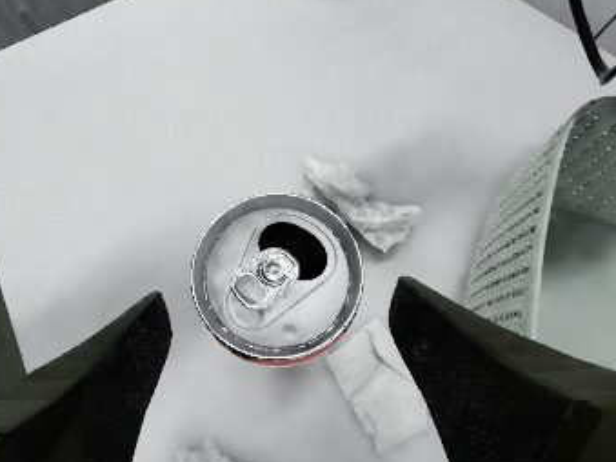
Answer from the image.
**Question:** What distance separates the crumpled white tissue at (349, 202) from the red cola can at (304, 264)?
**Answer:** 6.0 inches

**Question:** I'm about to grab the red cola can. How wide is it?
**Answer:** 2.1 inches

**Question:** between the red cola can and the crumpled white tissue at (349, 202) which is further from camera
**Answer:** the crumpled white tissue

